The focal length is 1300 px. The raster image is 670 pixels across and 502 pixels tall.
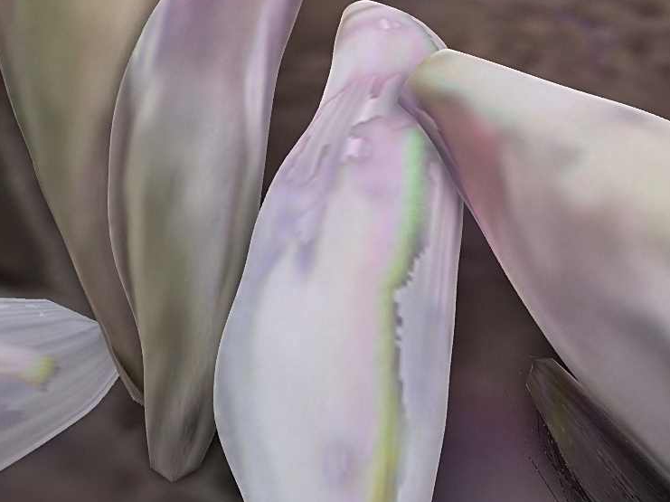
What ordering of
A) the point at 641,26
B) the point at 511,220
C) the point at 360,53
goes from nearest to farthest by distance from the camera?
1. the point at 511,220
2. the point at 360,53
3. the point at 641,26

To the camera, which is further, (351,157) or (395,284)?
(351,157)

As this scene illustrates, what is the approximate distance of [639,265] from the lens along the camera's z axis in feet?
0.824

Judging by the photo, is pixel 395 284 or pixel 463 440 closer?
pixel 395 284

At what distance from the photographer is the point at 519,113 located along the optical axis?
0.280 meters

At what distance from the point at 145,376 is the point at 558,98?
4.31 inches

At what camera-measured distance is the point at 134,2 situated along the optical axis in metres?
0.347

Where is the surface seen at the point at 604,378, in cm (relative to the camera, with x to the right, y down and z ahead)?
(5.4, 2.6, 25.9)

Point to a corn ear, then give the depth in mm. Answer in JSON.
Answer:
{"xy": [7, 366], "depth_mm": 289}

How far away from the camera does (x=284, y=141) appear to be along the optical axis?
34.9 centimetres

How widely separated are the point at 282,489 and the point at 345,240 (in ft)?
0.178

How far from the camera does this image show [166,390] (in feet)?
0.933

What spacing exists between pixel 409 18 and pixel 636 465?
130 mm

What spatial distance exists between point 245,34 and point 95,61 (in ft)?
0.135

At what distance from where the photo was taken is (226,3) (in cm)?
32.8

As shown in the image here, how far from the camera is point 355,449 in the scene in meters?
0.237

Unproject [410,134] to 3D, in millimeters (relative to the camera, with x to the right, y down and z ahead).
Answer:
(17, -26, 291)

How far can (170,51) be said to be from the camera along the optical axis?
31.9 cm
